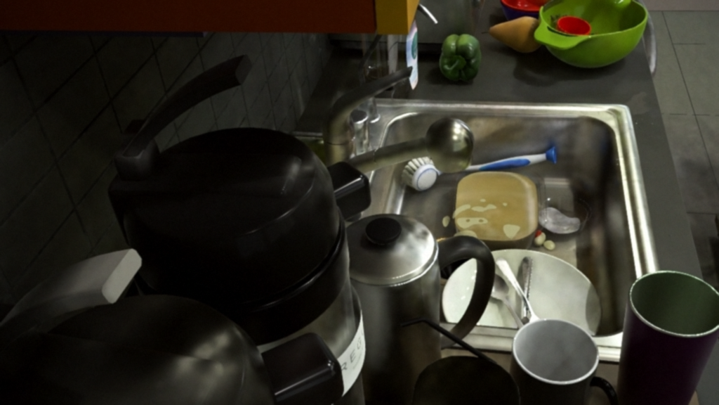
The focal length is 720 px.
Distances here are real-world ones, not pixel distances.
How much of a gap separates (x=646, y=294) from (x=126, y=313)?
1.663 feet

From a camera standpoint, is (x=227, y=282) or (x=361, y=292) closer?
(x=227, y=282)

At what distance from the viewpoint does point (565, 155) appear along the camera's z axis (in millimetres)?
1239

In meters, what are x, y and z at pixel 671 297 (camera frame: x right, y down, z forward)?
(0.301, 0.091, 0.691)

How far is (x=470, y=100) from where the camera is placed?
1.266 metres

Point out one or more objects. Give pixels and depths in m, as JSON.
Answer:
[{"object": "coffee pot lid", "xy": [385, 242], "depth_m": 0.639}]

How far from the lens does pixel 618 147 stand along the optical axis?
3.660 feet

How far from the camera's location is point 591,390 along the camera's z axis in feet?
2.252

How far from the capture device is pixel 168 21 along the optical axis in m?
0.440

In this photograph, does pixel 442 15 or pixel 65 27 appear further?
pixel 442 15

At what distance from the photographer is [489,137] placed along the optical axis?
1247 mm

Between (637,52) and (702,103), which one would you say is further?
(702,103)

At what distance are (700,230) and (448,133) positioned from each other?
65.63 inches

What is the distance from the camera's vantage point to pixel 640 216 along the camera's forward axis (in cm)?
97.9

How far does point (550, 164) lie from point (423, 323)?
0.672 meters

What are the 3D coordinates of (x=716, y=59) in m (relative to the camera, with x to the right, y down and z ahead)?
(1.516, -0.607, 3.038)

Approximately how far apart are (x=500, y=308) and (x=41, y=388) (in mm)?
792

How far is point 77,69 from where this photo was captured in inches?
23.99
